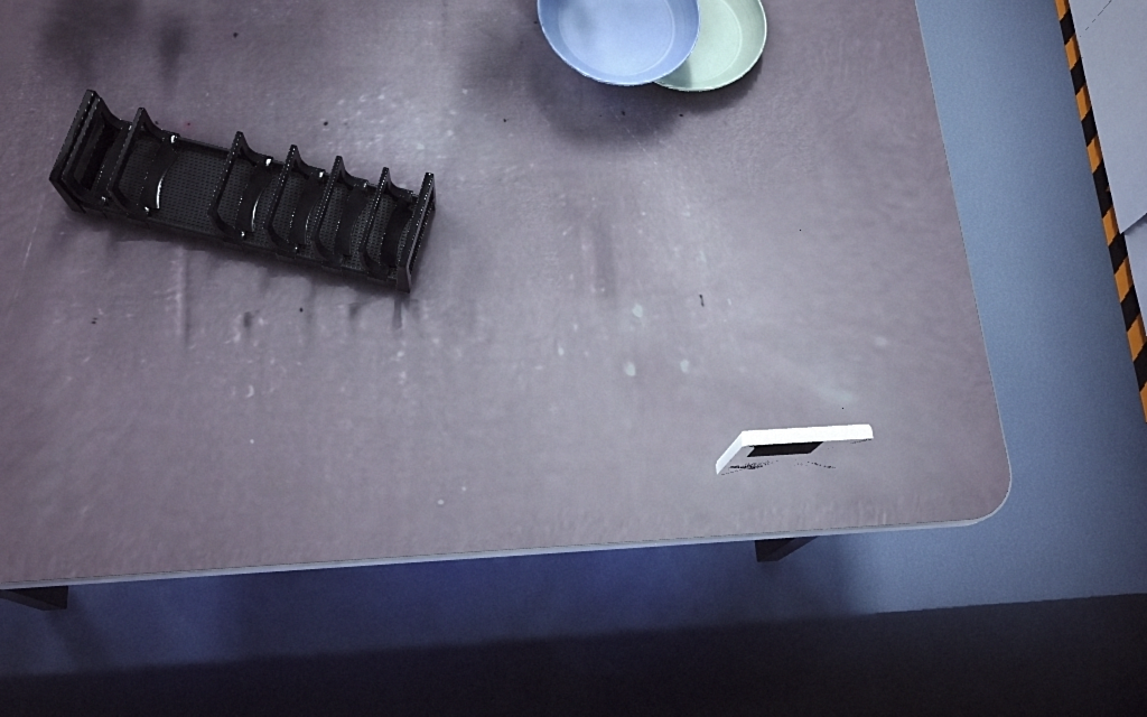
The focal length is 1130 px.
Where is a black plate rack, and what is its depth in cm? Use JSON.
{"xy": [246, 187], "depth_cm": 129.5}
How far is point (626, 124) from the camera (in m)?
1.386
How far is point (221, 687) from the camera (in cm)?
185.8
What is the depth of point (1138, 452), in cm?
212.1
